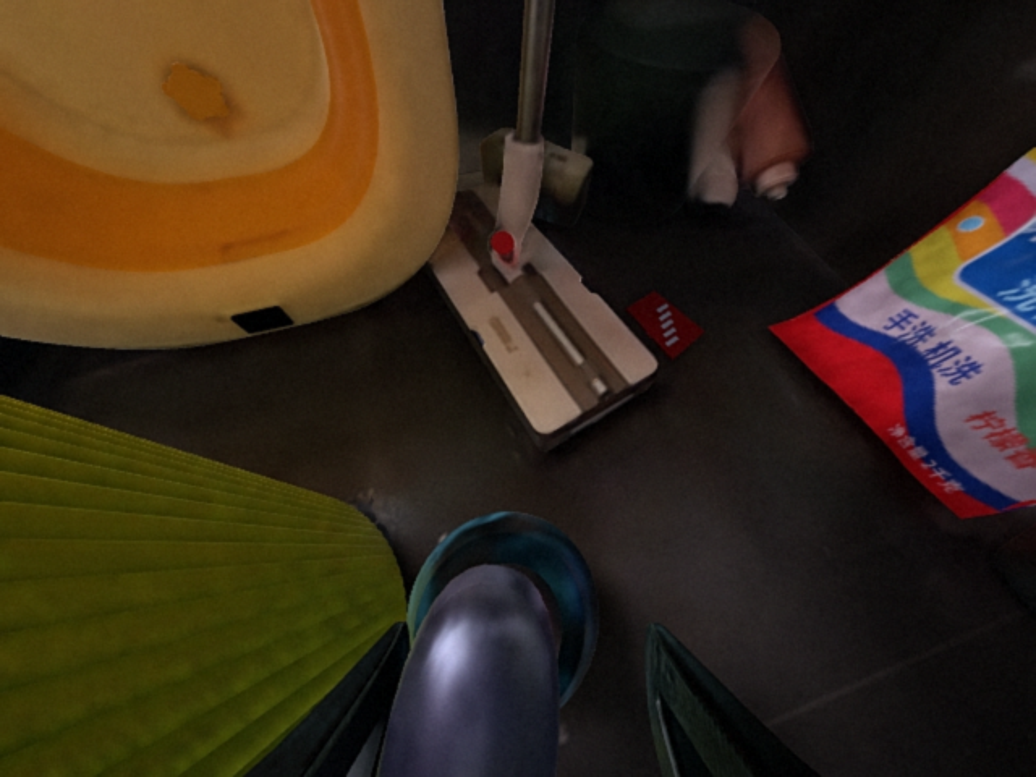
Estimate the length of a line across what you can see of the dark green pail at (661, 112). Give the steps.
Real size: about 19.1 cm
Edges: (573, 112), (743, 112)
Size in pixels = 743 - 573 = 170 px
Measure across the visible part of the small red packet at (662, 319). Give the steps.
Real size: about 8.3 cm
Edges: (643, 298), (688, 346)
Size in pixels = sqrt((688 - 643)^2 + (346 - 298)^2) = 66 px
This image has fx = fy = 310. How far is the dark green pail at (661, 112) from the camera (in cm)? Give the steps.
Distance from the camera = focal length * real size / size in pixels = 310 * 19.1 / 170 = 34.8 cm
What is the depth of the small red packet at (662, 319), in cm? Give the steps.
Distance from the camera = focal length * real size / size in pixels = 310 * 8.3 / 66 = 39.0 cm
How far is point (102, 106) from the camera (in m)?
0.312
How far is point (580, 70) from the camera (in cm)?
35.3
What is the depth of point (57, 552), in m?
0.068
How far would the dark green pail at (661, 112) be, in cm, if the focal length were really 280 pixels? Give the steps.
Distance from the camera = focal length * real size / size in pixels = 280 * 19.1 / 170 = 31.5 cm
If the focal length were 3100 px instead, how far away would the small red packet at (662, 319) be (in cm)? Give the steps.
Distance from the camera = focal length * real size / size in pixels = 3100 * 8.3 / 66 = 389.8 cm
